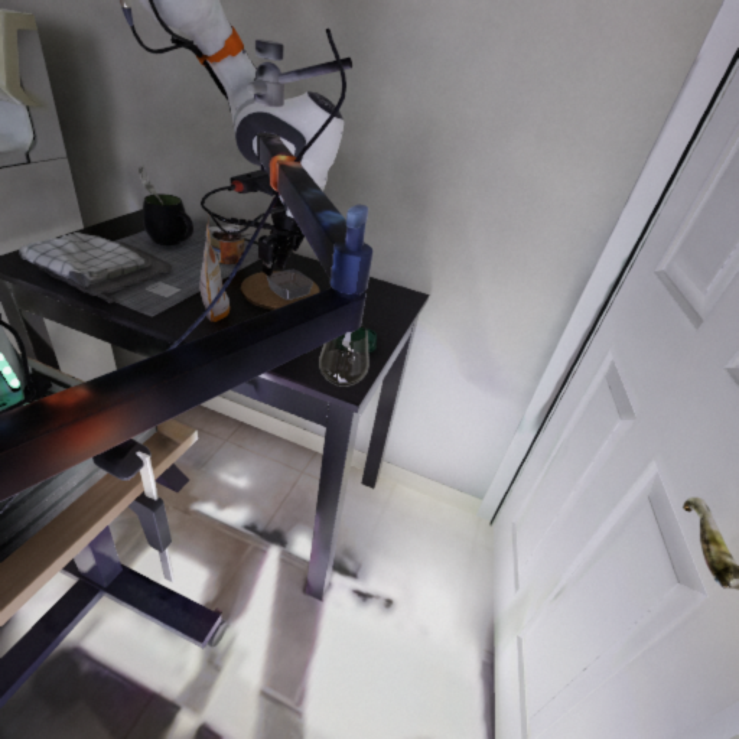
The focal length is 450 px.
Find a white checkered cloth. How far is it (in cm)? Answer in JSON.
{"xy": [61, 256], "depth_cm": 97.5}
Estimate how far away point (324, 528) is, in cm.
105.5
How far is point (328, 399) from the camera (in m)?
0.810
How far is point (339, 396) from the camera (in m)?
0.807
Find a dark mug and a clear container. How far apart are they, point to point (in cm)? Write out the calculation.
Dark mug: pixel (166, 218), depth ≈ 111.7 cm
Clear container: pixel (280, 280), depth ≈ 107.8 cm
Gap across the image ≈ 33.2 cm
Depth gap = 111.7 − 107.8 = 3.9 cm
Total distance = √(gap across the image² + depth gap²) = √(33.2² + 3.9²) = 33.4 cm
